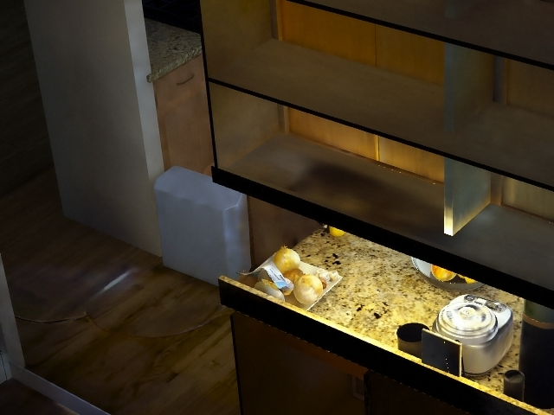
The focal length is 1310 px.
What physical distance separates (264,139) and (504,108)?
2.836 feet

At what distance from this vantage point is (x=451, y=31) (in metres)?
3.15

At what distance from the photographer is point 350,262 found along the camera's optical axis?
4.36 meters

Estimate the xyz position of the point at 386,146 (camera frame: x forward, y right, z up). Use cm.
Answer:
(385.9, 32.3, 18.0)

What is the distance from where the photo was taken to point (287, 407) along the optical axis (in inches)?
183.30

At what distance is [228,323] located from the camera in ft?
18.40

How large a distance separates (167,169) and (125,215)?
323mm

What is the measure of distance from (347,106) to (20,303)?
2755 mm

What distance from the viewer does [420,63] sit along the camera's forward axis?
142.78 inches

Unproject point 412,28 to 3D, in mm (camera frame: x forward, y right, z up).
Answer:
(3176, 329, 434)

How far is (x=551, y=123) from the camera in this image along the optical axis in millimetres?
3383

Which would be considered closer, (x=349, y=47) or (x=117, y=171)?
(x=349, y=47)

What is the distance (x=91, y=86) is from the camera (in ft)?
18.97

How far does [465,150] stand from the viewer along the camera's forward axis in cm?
329.6

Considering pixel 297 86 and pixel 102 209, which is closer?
pixel 297 86

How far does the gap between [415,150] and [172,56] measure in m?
2.20

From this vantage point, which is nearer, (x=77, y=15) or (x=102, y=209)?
(x=77, y=15)

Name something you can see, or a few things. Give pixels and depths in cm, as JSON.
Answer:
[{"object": "dark cylinder", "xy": [515, 386], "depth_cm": 359.0}]
